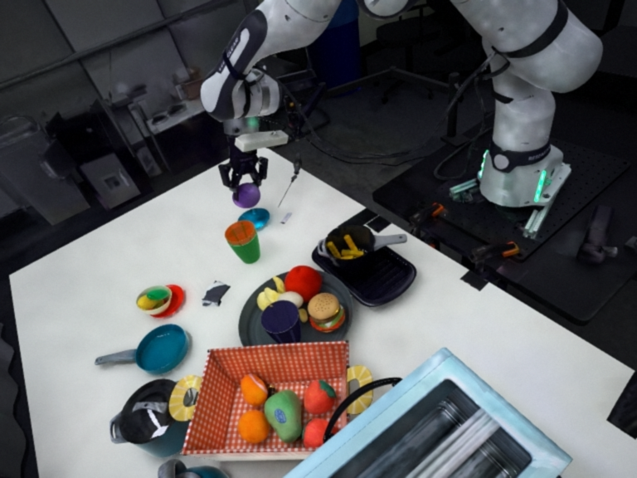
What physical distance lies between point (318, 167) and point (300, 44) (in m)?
2.007

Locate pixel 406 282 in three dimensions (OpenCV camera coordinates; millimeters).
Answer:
(190, 94, 838)

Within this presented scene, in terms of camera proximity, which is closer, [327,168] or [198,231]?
[198,231]

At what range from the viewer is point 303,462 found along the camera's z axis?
459 mm

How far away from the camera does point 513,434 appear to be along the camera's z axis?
440 millimetres

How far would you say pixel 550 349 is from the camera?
70.8 cm

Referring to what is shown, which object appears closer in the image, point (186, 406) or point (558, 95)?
point (186, 406)

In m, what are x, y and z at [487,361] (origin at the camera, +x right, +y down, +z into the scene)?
(0.310, 0.224, 0.714)

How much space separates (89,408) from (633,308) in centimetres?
188.5

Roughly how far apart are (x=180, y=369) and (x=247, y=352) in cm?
20.7

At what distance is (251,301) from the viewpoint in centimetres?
88.5

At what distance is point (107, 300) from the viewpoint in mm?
1018

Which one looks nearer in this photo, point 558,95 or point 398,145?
point 558,95

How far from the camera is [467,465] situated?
1.669ft

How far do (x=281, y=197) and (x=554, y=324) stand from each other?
78.3 centimetres

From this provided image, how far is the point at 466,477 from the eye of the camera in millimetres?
500

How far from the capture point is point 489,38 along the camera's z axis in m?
0.677
